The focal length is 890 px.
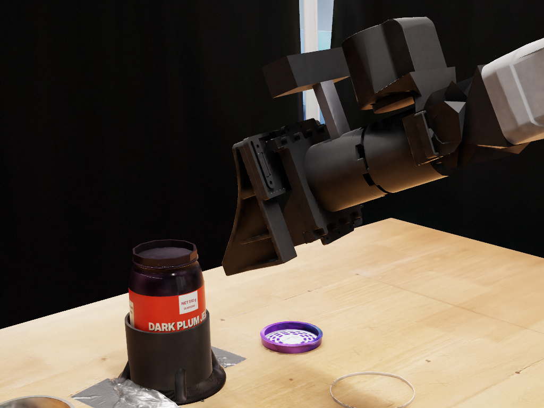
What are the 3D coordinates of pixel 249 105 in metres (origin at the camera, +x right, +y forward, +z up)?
(-0.038, 1.501, 0.165)

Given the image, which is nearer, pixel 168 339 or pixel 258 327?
pixel 168 339

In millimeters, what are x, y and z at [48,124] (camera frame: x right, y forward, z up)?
(-324, 1291, 115)

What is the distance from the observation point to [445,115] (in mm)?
599

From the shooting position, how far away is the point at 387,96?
0.668 m

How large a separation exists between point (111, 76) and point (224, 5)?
23.2cm

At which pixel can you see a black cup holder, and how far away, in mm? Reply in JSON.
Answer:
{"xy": [185, 357], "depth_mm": 824}

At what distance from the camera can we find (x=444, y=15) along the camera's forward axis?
134.4 cm

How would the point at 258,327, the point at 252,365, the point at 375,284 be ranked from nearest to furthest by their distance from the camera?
the point at 252,365, the point at 258,327, the point at 375,284

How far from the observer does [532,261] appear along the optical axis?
1196 mm

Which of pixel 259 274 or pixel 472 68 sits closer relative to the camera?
pixel 259 274

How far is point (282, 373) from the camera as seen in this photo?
0.879 m

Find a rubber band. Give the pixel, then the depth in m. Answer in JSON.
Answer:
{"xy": [406, 382], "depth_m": 0.853}

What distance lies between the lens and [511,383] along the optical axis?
33.55 inches

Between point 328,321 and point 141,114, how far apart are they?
528 millimetres

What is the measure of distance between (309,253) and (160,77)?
0.378 meters

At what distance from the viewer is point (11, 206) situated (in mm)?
1292

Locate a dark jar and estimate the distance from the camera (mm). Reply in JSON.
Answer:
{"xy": [176, 291], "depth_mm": 809}

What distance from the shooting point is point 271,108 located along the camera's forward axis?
153.0 cm

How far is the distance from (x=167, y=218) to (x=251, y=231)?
737 mm
